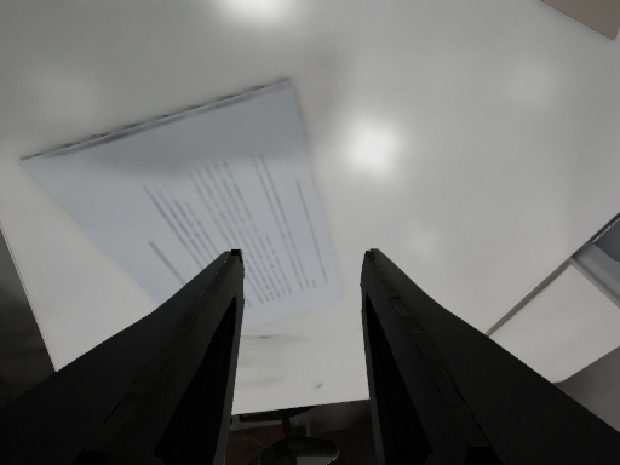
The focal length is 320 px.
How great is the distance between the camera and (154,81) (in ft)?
0.52

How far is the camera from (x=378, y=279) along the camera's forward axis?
7.7 cm

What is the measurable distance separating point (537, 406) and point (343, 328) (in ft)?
1.07

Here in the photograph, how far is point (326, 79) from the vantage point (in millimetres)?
174

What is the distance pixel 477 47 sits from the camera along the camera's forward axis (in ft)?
0.59

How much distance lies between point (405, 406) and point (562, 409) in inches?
1.76

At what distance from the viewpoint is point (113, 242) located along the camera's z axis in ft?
0.70

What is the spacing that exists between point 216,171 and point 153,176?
0.117ft

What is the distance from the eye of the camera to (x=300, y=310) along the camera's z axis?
1.023ft

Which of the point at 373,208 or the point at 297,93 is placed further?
the point at 373,208

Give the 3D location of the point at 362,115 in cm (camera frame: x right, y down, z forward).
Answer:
(3.2, -7.0, 19.2)

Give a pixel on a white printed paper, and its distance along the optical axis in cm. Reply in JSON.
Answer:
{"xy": [205, 155], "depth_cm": 18.6}

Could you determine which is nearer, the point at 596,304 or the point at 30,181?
the point at 30,181

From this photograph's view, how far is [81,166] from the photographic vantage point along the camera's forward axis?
175 mm

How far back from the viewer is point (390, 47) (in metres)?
0.17

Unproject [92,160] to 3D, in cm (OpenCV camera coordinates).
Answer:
(-11.8, -3.9, 17.4)

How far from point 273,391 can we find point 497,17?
1.455 ft

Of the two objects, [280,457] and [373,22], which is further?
[280,457]
